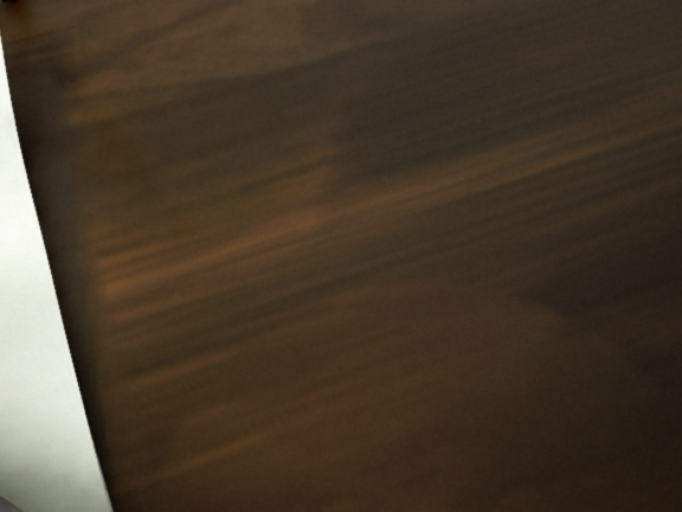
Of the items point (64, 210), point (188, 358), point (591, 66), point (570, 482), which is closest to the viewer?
point (570, 482)

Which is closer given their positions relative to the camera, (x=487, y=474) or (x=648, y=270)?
(x=487, y=474)

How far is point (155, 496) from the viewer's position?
146 mm

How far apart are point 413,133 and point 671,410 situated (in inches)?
3.35

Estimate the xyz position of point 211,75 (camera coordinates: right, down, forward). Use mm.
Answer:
(-32, -45, 224)

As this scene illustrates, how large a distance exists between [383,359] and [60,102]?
11.1cm

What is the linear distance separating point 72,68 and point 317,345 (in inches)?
4.41

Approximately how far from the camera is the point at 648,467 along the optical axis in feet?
0.47

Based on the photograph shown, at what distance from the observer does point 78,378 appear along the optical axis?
0.533ft

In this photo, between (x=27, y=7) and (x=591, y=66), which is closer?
(x=591, y=66)

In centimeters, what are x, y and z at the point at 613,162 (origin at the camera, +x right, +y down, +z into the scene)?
(5.9, -2.0, 19.3)

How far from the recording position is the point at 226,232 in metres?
0.19

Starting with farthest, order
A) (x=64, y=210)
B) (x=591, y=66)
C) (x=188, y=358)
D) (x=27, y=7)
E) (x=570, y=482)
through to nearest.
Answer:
1. (x=27, y=7)
2. (x=591, y=66)
3. (x=64, y=210)
4. (x=188, y=358)
5. (x=570, y=482)

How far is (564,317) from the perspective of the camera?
0.17 metres

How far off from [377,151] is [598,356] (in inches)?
2.73

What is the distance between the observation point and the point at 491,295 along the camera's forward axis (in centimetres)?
17.0

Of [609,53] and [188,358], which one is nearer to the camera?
[188,358]

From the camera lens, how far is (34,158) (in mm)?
206

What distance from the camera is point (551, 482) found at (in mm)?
143

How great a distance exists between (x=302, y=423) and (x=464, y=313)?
0.123 ft

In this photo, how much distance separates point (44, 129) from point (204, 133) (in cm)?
3.9

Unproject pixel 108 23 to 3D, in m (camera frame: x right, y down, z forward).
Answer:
(-0.063, -0.063, 0.243)

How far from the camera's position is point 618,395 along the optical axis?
0.503 feet
